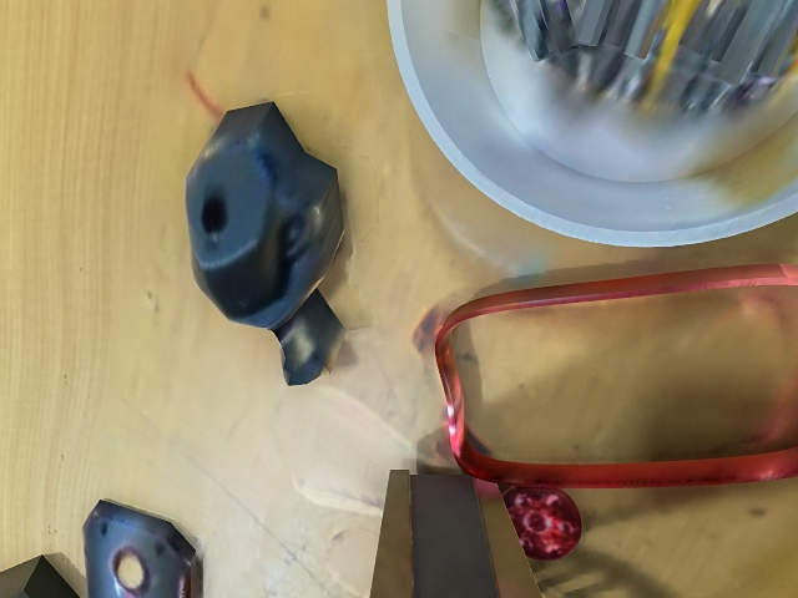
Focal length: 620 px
Q1. Need the left-right offset of point [284, 130] wrt the fingertips.
A1. Maybe 1.3 inches left.

Q2. how far to point [52, 586] from gripper tips in each direction
A2. 4.6 inches left, 2.2 inches down and 1.7 inches forward, relative to the hand.

Q3. Determine if the end effector, advanced 1.3 inches along its pointing direction, would still be short of point [284, 130]. Write 1 for yes and 0 for no.
A3. 0

Q4. In the picture from the camera on the wrist, what's the up/down difference between point [268, 170] and the gripper's direction line?
A4. Moving 2.9 inches up aligns it.

Q5. how far in front of the tool tip is point [268, 170], along the approach
A5. About 0.2 inches.

Q6. What lateral correction lines the TCP up with point [268, 170]?
A6. Something like 1.3 inches left.

